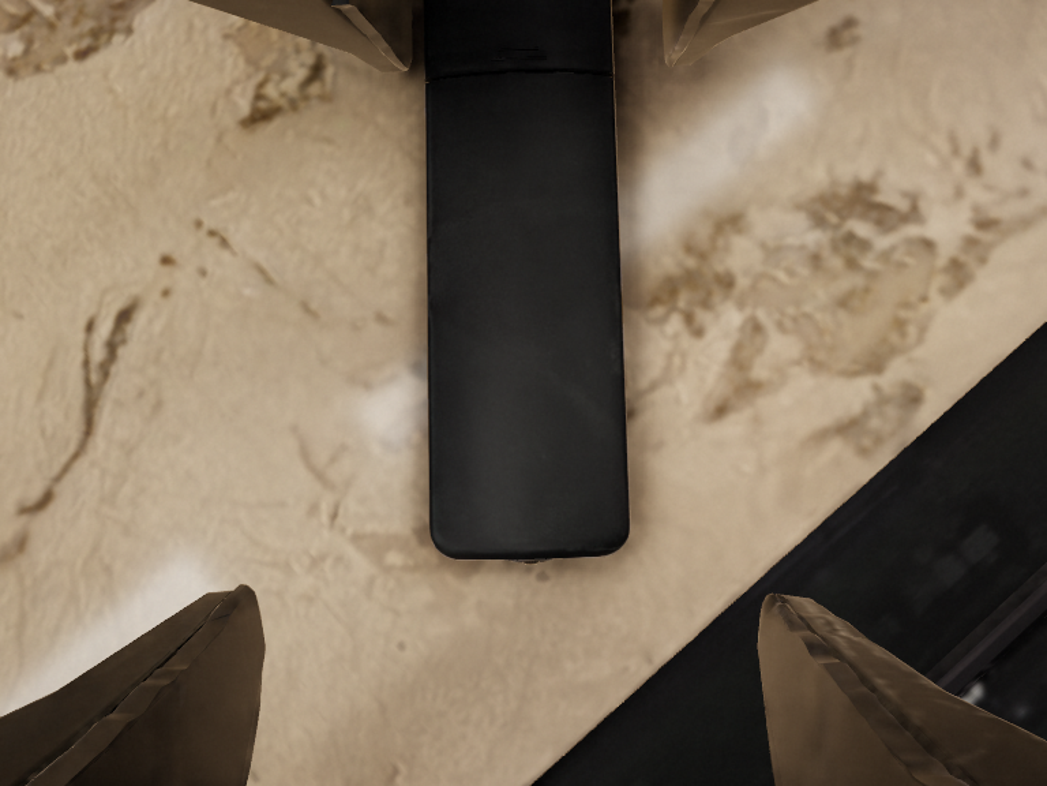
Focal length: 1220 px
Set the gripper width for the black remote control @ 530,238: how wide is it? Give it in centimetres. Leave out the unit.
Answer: 4
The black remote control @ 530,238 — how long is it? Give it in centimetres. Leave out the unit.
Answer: 10
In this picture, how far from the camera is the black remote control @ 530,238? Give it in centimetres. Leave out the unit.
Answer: 24
